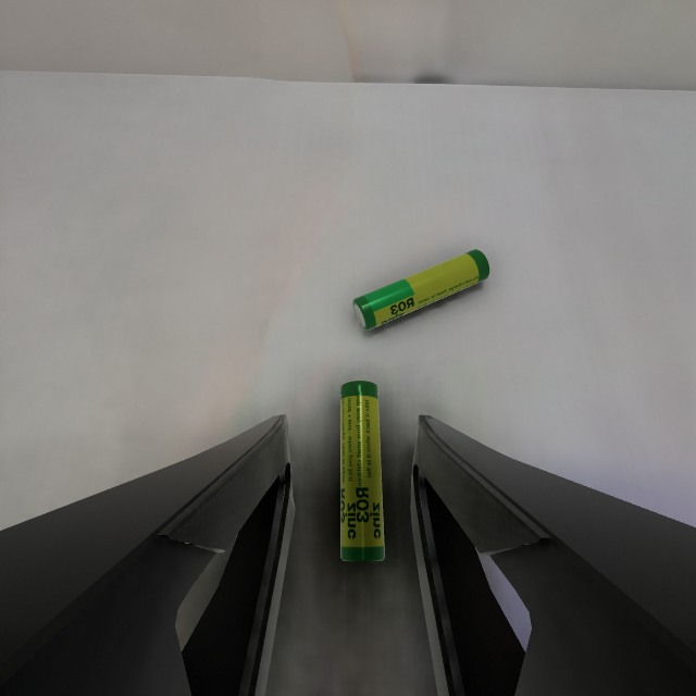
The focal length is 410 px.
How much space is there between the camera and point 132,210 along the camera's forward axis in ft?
0.465

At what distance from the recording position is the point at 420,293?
0.389 feet

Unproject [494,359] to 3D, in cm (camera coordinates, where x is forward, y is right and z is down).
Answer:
(12.0, 4.3, 0.3)

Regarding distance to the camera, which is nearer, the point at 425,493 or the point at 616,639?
the point at 616,639

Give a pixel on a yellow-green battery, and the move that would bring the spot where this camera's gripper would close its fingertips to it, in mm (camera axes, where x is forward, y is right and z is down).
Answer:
(449,278), offset (23, 30, -43)

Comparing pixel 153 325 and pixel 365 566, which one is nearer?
pixel 365 566

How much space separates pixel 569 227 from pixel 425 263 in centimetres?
5.3

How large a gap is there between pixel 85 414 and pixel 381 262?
0.098 meters

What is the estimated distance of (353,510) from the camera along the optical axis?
0.094 meters

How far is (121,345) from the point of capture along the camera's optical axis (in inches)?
4.77

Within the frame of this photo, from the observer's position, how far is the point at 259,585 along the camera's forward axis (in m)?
0.074

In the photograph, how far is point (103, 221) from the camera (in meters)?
0.140

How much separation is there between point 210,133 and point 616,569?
0.177 metres

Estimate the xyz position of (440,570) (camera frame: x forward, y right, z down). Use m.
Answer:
(0.075, 0.017, 0.041)

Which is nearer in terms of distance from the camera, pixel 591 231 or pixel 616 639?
pixel 616 639

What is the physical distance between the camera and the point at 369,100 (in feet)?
0.543

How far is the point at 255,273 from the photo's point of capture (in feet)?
0.432

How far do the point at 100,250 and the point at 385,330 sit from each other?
0.098 m
